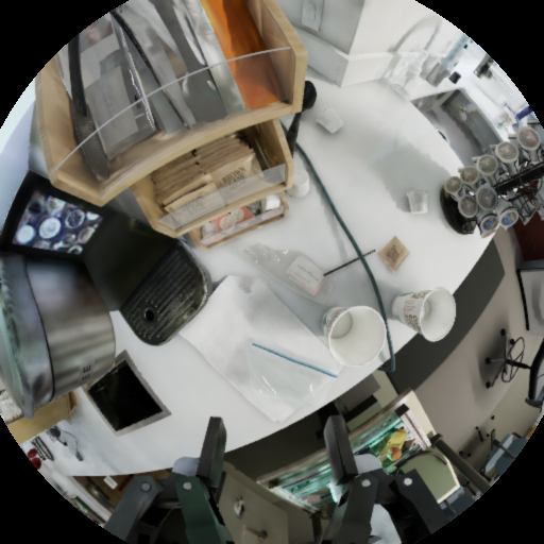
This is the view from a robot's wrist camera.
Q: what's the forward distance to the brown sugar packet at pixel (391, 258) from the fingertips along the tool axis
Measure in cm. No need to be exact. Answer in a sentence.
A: Depth-wise, along the approach, the brown sugar packet at pixel (391, 258) lies in front of the fingers by 29 centimetres.
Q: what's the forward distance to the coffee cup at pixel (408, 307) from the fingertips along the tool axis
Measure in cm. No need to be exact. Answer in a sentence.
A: Depth-wise, along the approach, the coffee cup at pixel (408, 307) lies in front of the fingers by 20 centimetres.
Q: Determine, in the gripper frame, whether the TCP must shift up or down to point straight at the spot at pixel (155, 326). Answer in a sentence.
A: In the end effector's frame, pointing straight at the spot at pixel (155, 326) requires the gripper to move down.
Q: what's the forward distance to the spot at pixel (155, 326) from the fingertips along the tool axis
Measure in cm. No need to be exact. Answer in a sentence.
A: Depth-wise, along the approach, the spot at pixel (155, 326) lies in front of the fingers by 22 centimetres.
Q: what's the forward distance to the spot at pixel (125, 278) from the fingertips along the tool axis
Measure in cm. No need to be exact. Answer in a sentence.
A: Depth-wise, along the approach, the spot at pixel (125, 278) lies in front of the fingers by 21 centimetres.
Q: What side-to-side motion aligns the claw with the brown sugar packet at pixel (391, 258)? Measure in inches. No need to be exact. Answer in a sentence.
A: To line the gripper up with the brown sugar packet at pixel (391, 258), it needs to move 9 inches to the right.
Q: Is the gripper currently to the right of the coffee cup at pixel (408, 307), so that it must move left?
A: Nope
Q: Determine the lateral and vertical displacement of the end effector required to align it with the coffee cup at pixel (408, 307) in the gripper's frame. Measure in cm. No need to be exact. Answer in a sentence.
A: To line the gripper up with the coffee cup at pixel (408, 307) in its own frame, it should move 23 centimetres to the right and 4 centimetres down.
